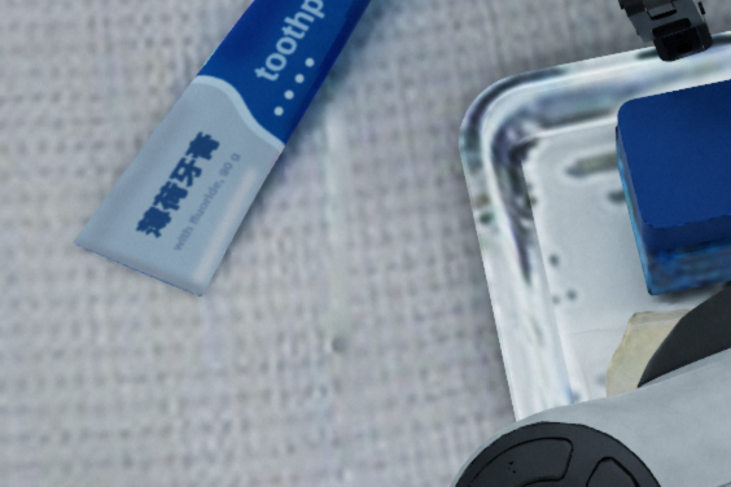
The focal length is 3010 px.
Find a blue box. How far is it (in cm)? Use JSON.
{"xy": [697, 216], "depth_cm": 115.0}
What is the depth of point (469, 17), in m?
1.260
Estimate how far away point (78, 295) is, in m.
1.208
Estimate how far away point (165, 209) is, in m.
1.216
